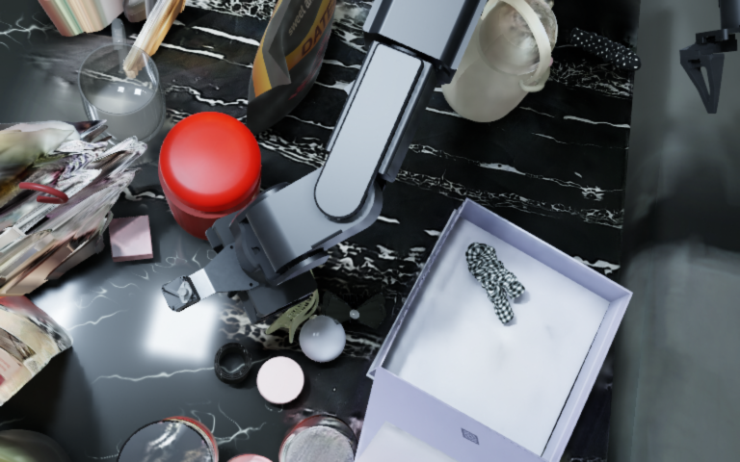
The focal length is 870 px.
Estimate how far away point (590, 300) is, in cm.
105.4
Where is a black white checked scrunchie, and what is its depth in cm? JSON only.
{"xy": [485, 259], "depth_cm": 101.4}
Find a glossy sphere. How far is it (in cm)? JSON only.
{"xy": [321, 346], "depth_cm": 94.8}
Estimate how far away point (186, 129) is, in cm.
86.8
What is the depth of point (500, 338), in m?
1.023
